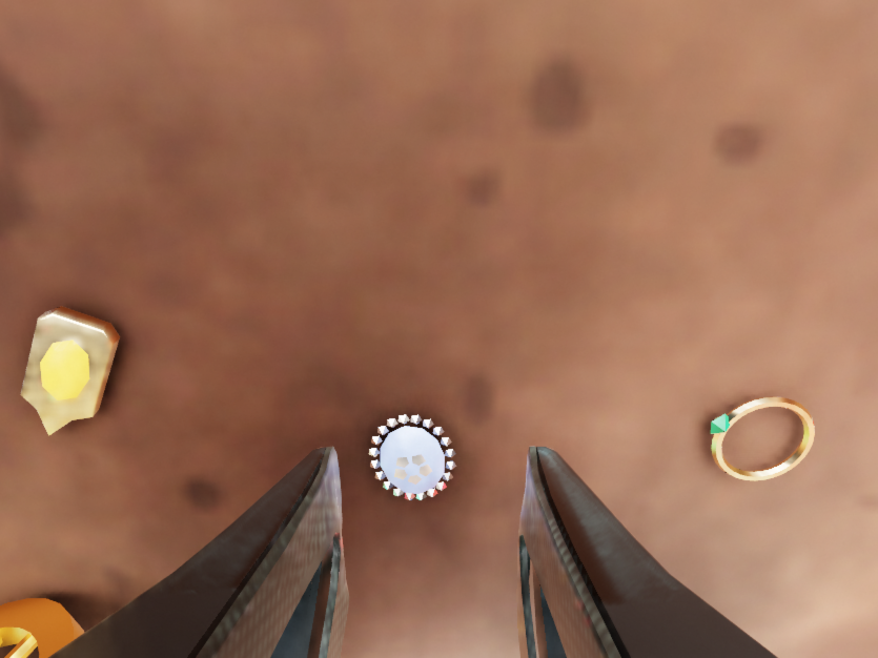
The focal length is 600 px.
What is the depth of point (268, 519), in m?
0.07
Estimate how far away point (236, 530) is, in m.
0.06
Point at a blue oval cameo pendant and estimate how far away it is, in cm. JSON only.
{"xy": [407, 454], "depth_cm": 10.7}
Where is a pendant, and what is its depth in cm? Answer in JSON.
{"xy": [77, 369], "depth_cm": 9.9}
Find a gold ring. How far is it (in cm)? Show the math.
Pixel: (772, 472)
Edges: (711, 441), (813, 435)
Size in pixels = √((813 - 711)² + (441 - 435)²) = 102 px
Real size ≈ 1.9 cm
Depth = focal length × real size / size in pixels = 600 × 1.9 / 102 = 11.2 cm
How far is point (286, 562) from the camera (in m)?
0.06
